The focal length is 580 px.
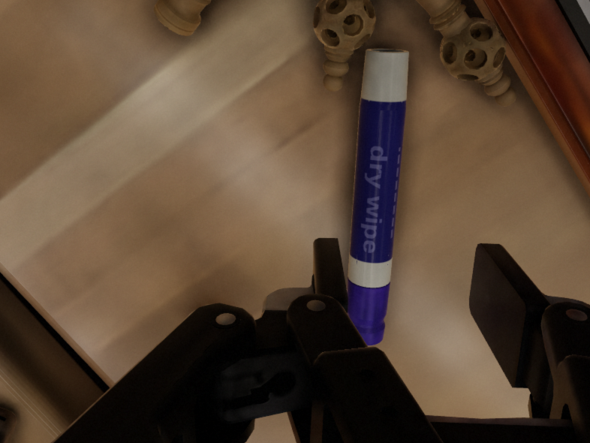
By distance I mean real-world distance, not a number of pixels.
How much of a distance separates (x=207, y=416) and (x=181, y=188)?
13.1 cm

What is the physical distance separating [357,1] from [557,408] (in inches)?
5.45

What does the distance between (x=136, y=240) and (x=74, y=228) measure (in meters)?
0.026

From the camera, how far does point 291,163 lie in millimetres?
231

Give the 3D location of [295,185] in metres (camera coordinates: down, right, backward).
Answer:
(-0.015, 0.000, -0.235)

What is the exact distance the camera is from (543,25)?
0.638ft

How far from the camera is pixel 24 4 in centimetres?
21.1

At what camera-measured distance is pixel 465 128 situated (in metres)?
0.225

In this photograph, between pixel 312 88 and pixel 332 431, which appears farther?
pixel 312 88

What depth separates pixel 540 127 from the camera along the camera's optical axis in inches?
8.83

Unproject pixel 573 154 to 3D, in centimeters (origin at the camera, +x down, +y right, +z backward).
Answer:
(-2.5, 10.2, -21.5)

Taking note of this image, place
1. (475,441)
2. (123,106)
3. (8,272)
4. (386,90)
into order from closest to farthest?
(475,441)
(386,90)
(123,106)
(8,272)

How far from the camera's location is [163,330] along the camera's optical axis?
26.1 centimetres

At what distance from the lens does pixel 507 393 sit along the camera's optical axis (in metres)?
0.268

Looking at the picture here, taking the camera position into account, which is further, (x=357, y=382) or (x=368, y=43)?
(x=368, y=43)

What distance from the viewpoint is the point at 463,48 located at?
19.4 cm

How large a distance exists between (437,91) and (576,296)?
10.7 cm

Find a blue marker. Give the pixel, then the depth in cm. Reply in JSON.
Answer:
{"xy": [374, 131], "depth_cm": 20.9}
